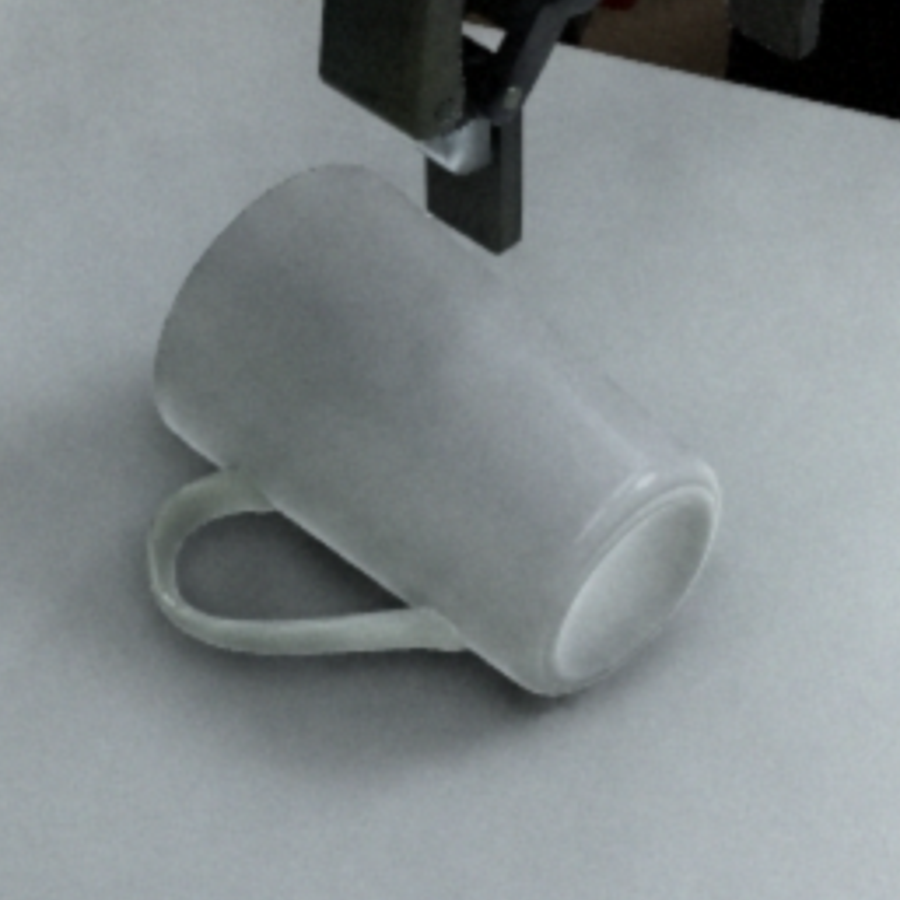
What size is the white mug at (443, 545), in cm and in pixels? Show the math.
True size ~ 13.9 cm
Edges: (171, 304), (595, 680)
Size in pixels = sqrt((595 - 171)**2 + (680 - 304)**2) = 567 px
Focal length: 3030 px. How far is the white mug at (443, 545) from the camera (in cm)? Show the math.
Depth = focal length * true size / size in pixels = 3030 * 13.9 / 567 = 74.3 cm
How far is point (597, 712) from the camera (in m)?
0.745
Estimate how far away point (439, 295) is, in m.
0.734
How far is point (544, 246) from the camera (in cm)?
86.8
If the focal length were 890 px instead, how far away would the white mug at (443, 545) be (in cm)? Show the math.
Depth = focal length * true size / size in pixels = 890 * 13.9 / 567 = 21.8 cm
